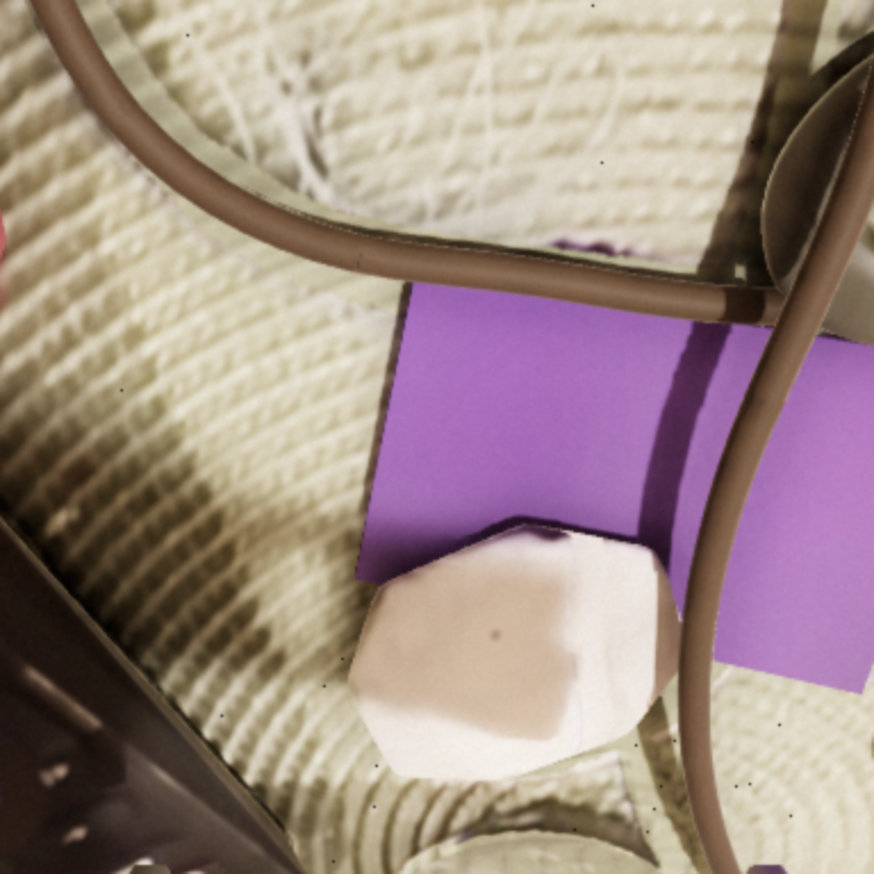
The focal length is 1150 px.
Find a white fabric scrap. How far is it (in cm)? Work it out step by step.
Location: (458, 642)
Edge pixels: (357, 710), (672, 594)
Size in pixels = √((672 - 357)² + (710 - 594)²) = 336 px
Physical size ≈ 5.9 cm
Depth = focal length × physical size / size in pixels = 1150 × 5.9 / 336 = 20.2 cm
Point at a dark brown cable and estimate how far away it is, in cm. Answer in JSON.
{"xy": [809, 299], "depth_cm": 14.3}
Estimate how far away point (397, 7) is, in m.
0.145
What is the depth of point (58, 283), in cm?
16.6
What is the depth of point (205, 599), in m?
0.195
